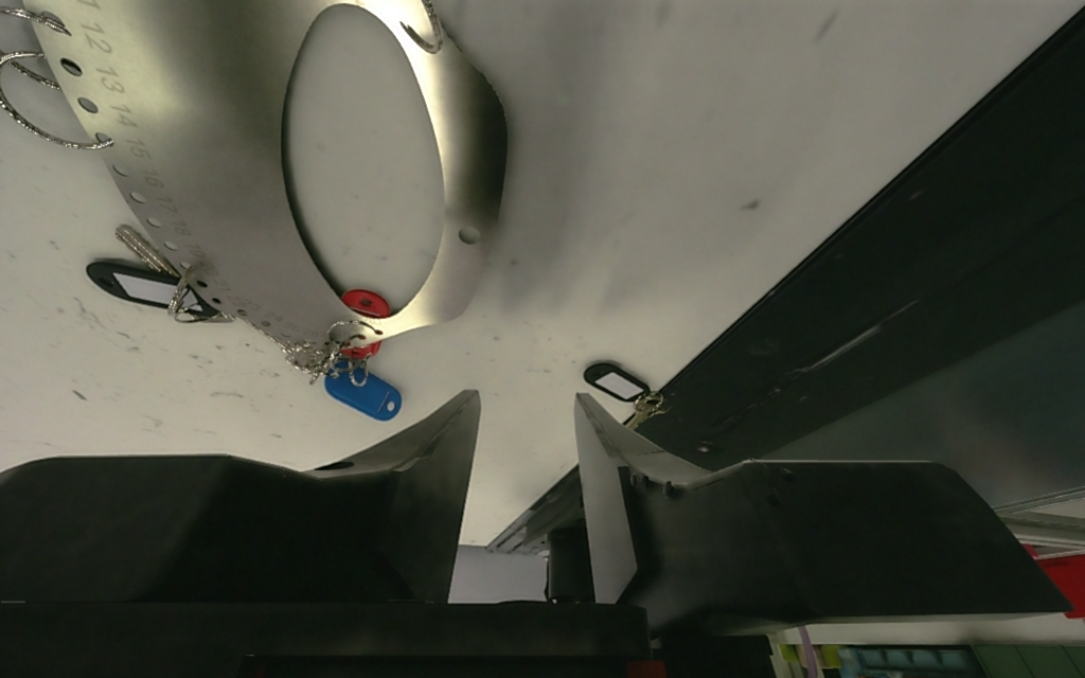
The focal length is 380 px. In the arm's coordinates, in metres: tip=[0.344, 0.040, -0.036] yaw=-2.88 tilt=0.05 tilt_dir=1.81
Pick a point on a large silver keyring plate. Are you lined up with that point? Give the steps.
Large silver keyring plate: pixel (219, 192)
Spot straight below the gripper: (528, 302)
Error right in the image ~ -0.099 m
Error up in the image ~ 0.059 m
Image right, in the arm's axes = (cos(yaw), sin(yaw)) = (cos(-2.88), sin(-2.88)) = (-0.966, -0.259)
Image up, in the arm's axes = (-sin(yaw), cos(yaw)) = (0.259, -0.966)
Move = error right * image right + error up * image up = -0.099 * (-0.966, -0.259) + 0.059 * (0.259, -0.966) = (0.111, -0.031) m
New position = tip + move = (0.344, 0.040) + (0.111, -0.031) = (0.455, 0.009) m
Length of the move = sqrt(0.111**2 + (-0.031)**2) = 0.115 m
Lined up (within 0.02 m)? 0.115 >= 0.02, so no
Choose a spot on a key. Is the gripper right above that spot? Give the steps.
Key: pixel (636, 393)
Spot straight below the gripper: (528, 302)
Error right in the image ~ 0.064 m
Error up in the image ~ -0.074 m
Image right, in the arm's axes = (cos(yaw), sin(yaw)) = (cos(-2.88), sin(-2.88)) = (-0.966, -0.259)
Image up, in the arm's axes = (-sin(yaw), cos(yaw)) = (0.259, -0.966)
Move = error right * image right + error up * image up = 0.064 * (-0.966, -0.259) + (-0.074) * (0.259, -0.966) = (-0.081, 0.055) m
New position = tip + move = (0.344, 0.040) + (-0.081, 0.055) = (0.263, 0.095) m
Length of the move = sqrt((-0.081)**2 + 0.055**2) = 0.098 m
Lined up (within 0.02 m)? 0.098 >= 0.02, so no
